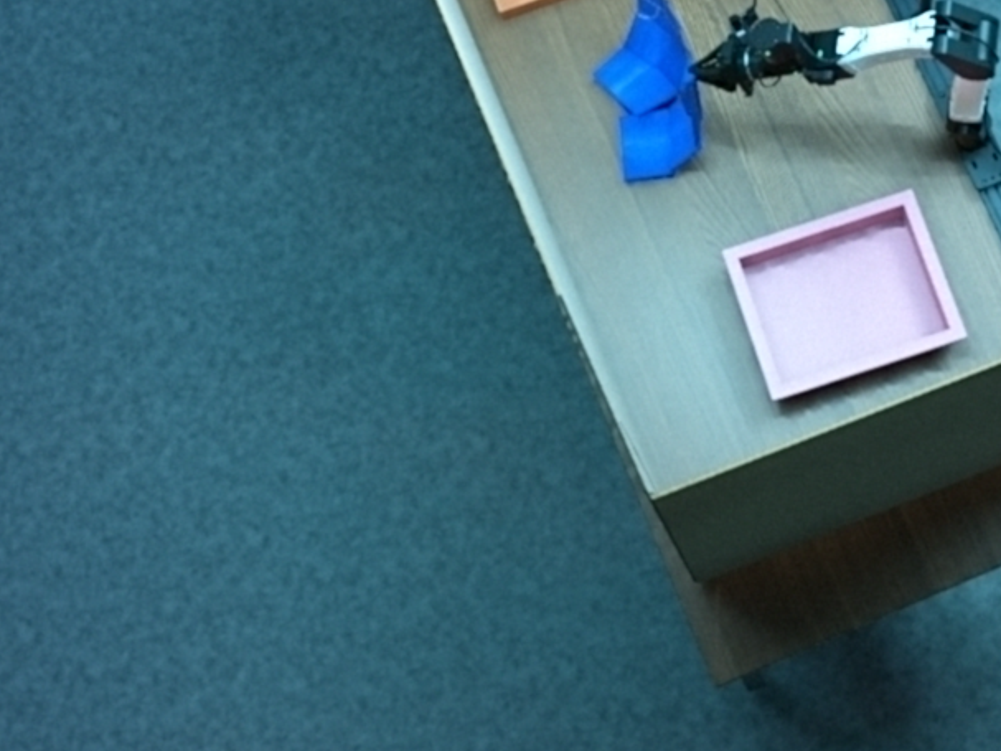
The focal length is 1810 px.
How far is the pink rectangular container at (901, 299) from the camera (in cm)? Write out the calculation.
Actual span: about 35.0 cm
Edges: (748, 326), (939, 263)
Span in pixels = sqrt((939 - 748)^2 + (326 - 263)^2) = 201 px
Distance from the camera = focal length * actual span / span in pixels = 1810 * 35.0 / 201 = 315.2 cm
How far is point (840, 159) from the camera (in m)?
3.28
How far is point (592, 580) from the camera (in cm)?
386.4
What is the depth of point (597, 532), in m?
3.89
